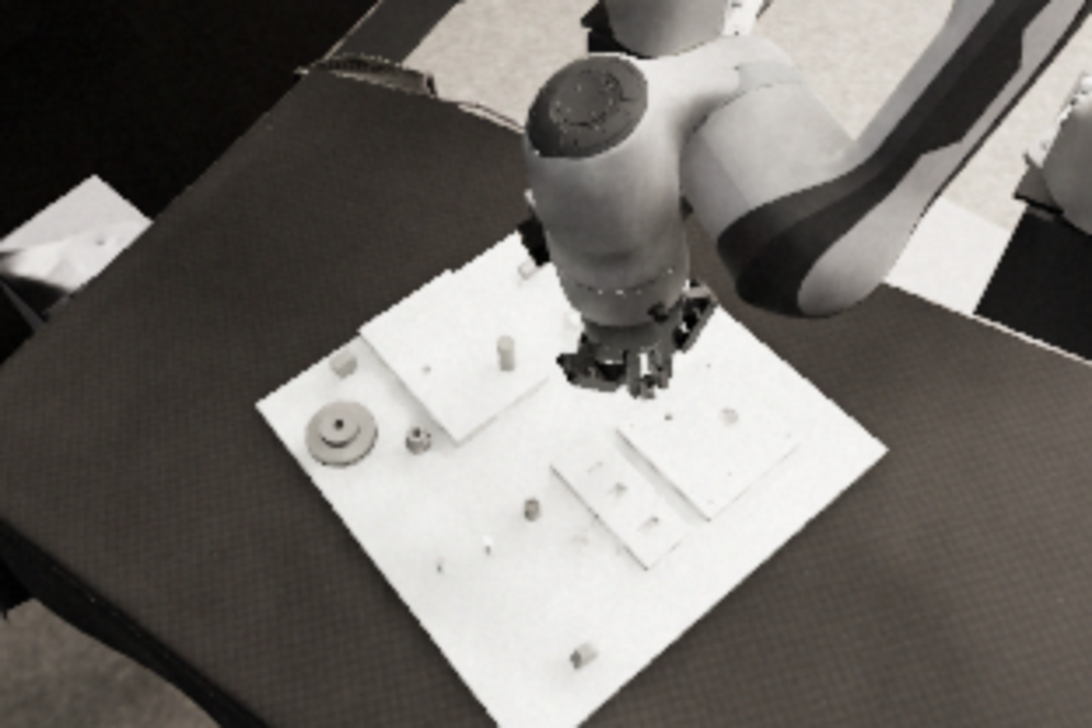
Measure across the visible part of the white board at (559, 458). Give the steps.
True span ≈ 38.2 cm
Endpoints: (392, 586), (738, 323)
Apparent span = √((738 - 392)² + (586 - 323)²) = 435 px
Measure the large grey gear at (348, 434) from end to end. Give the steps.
True span ≈ 6.2 cm
Endpoints: (305, 434), (377, 434)
Apparent span = 377 - 305 = 72 px
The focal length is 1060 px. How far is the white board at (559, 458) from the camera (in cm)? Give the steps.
Depth = focal length × true span / apparent span = 1060 × 38.2 / 435 = 93.1 cm
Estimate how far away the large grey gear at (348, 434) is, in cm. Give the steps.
Depth = focal length × true span / apparent span = 1060 × 6.2 / 72 = 91.3 cm
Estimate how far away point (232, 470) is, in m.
0.92
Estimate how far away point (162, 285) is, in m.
1.05
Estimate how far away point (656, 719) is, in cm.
77.0
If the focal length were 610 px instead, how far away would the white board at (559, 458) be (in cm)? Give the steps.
Depth = focal length × true span / apparent span = 610 × 38.2 / 435 = 53.6 cm
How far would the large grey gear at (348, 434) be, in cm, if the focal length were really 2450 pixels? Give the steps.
Depth = focal length × true span / apparent span = 2450 × 6.2 / 72 = 211.0 cm
